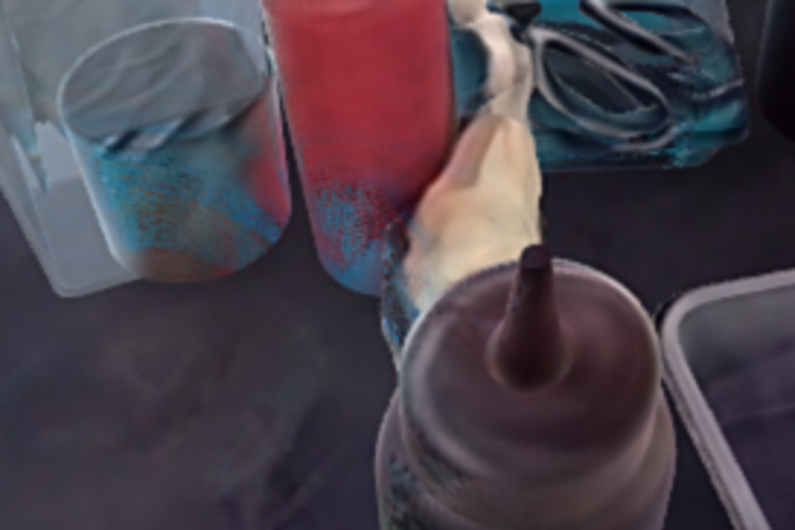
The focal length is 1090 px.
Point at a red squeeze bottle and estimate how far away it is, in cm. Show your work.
Pixel: (356, 85)
Edge pixels: (288, 124), (456, 99)
Span in the image = √((456 - 288)² + (124 - 99)²) = 170 px
True span ≈ 6.1 cm
Depth = focal length · true span / span in the image = 1090 · 6.1 / 170 = 39.1 cm
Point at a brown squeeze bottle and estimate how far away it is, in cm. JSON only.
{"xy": [569, 502], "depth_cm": 21.2}
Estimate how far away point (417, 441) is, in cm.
21.6
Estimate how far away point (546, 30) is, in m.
0.478
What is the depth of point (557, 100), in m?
0.448
